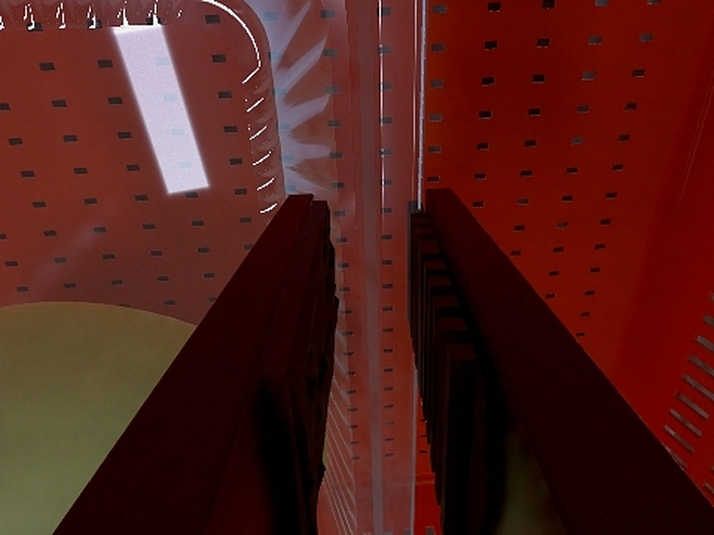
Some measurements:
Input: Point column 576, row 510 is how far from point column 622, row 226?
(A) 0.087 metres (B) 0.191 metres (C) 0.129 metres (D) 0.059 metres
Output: (C) 0.129 metres
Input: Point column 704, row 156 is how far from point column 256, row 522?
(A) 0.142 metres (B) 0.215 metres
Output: (A) 0.142 metres
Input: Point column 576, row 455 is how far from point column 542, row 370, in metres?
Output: 0.007 metres
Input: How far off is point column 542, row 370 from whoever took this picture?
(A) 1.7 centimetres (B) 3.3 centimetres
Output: (B) 3.3 centimetres
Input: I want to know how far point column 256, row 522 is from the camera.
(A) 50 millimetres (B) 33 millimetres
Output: (B) 33 millimetres
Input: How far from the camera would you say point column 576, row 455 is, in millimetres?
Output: 26 millimetres
